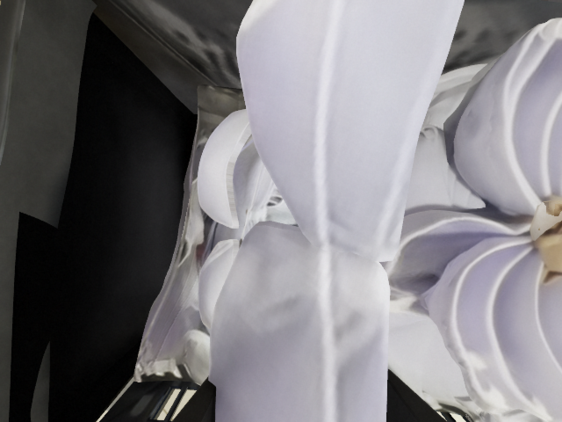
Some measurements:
is the spot at pixel <498, 301> nearer to camera compared to the white curved fabric @ <223, 212>
Return a boolean. Answer: True
How far does the camera sit from the spot at pixel <301, 139>? In cm, please. Answer: 7 centimeters
I want to know how far the spot at pixel <424, 411> is from the camera. In cm, please. Answer: 6 centimeters
How far away does the spot at pixel <259, 231> sit from the point where this was shot? In cm, please. Answer: 8 centimeters
how about the spot at pixel <415, 256>, is it farther than 8 centimeters from the camera
Return a boolean. Answer: True
What is the distance between the camera and the spot at pixel <6, 401>? In cm, please. Answer: 17 centimeters
What is the distance between the camera and the spot at pixel <136, 317>? In cm, please. Answer: 31 centimeters
